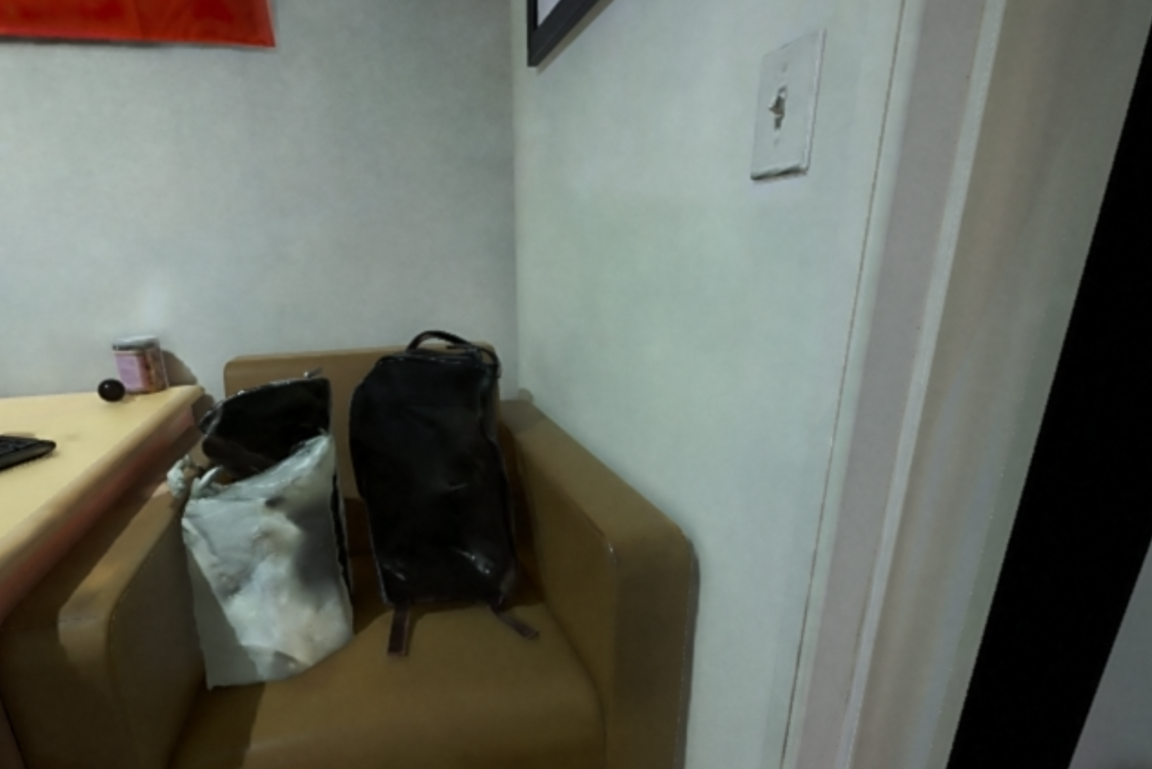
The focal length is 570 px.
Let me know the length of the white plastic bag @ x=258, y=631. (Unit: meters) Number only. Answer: 0.292
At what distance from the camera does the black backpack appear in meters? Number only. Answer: 0.974
